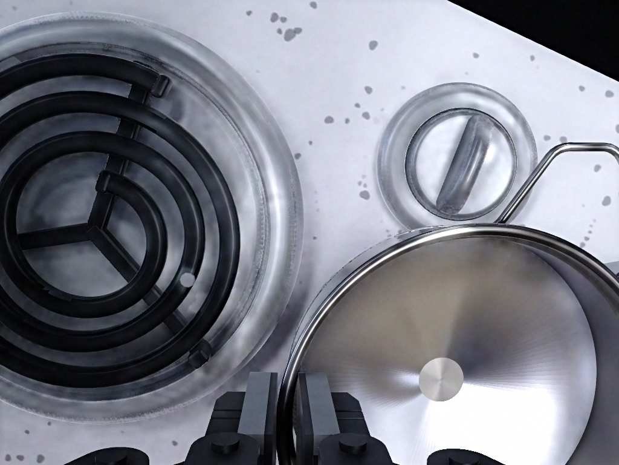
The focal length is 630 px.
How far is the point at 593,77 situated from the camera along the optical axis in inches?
8.36

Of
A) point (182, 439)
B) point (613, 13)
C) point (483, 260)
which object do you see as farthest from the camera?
point (613, 13)

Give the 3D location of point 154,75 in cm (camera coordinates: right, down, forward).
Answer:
(-4.6, -4.7, 18.9)

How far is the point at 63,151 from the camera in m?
0.191

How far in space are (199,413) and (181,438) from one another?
0.011m

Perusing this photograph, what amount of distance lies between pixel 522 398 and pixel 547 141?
87mm

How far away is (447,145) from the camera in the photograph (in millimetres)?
202

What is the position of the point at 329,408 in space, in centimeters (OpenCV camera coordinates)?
(0.4, 3.6, 13.0)

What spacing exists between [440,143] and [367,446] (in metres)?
0.116

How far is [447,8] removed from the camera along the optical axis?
0.208 meters

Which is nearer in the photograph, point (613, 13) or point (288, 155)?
point (288, 155)

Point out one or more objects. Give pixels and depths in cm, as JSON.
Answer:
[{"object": "dial", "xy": [468, 171], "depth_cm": 19.3}]

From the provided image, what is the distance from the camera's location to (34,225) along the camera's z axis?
0.206 m

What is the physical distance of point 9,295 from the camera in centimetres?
20.8

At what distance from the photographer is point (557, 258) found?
0.508 ft

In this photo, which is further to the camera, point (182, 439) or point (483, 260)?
point (182, 439)

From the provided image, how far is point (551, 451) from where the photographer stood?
183mm

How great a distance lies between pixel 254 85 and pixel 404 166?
56mm
